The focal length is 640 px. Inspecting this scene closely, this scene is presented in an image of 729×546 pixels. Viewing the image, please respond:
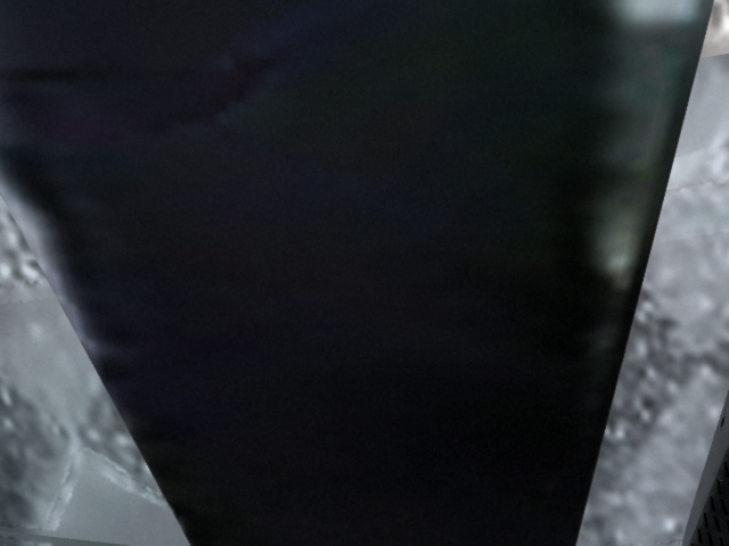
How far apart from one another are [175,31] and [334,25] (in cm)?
1.7

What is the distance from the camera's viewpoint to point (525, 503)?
0.11 metres

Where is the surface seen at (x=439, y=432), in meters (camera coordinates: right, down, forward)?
(0.011, 0.024, 0.098)

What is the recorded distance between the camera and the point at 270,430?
3.81 inches

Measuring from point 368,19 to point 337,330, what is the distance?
0.132 feet

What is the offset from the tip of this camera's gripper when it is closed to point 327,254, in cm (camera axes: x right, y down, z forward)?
(-0.3, -0.8, -1.5)

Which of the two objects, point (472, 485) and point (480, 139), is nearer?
point (480, 139)

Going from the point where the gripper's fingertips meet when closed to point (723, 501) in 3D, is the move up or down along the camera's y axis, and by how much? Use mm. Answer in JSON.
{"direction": "down", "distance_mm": 22}

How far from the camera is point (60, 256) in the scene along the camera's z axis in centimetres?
8.1

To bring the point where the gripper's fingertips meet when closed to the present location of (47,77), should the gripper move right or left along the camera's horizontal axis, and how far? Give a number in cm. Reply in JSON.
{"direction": "left", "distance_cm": 3.3}

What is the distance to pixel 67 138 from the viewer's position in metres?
0.07

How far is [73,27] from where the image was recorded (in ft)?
0.22

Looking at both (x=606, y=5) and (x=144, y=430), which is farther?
(x=144, y=430)

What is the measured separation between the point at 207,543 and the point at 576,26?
9.6cm

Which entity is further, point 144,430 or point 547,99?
point 144,430

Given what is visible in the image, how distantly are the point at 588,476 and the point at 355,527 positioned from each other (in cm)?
3.9

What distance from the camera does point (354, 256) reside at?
0.270 feet

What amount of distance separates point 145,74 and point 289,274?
1.15 inches

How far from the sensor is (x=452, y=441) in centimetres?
9.9

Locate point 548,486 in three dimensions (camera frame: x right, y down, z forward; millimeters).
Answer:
(30, 35, 104)

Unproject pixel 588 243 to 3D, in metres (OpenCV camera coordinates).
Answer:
(0.029, -0.004, 0.082)

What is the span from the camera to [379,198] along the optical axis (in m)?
0.08

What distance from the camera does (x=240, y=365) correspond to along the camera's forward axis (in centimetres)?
9.1

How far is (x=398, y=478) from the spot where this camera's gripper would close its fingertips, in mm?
28
